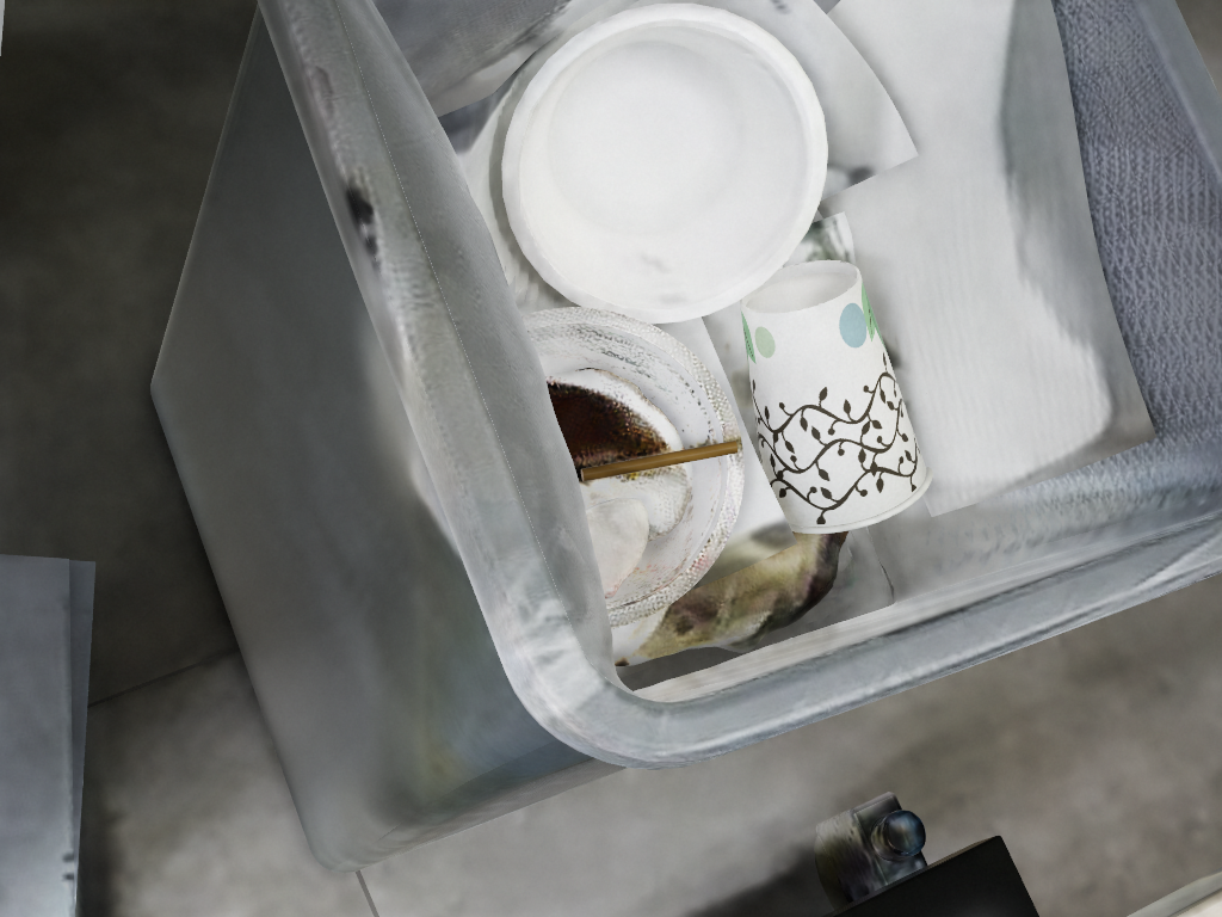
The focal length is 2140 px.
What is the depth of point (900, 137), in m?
1.04
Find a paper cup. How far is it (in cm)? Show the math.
Location: (814, 391)
Edge pixels: (755, 422), (893, 371)
Size in pixels = √((893 − 755)² + (422 − 371)²) = 147 px
Actual size ≈ 7.2 cm
Distance = focal length × actual size ÷ size in pixels = 2140 × 7.2 ÷ 147 = 104.8 cm
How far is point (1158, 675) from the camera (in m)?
1.49
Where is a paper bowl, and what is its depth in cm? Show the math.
Location: (667, 203)
Edge pixels: (510, 122), (820, 200)
Size in pixels = √((820 − 510)² + (200 − 122)²) = 320 px
Actual size ≈ 15.4 cm
Distance = focal length × actual size ÷ size in pixels = 2140 × 15.4 ÷ 320 = 103.0 cm
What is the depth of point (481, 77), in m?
1.06
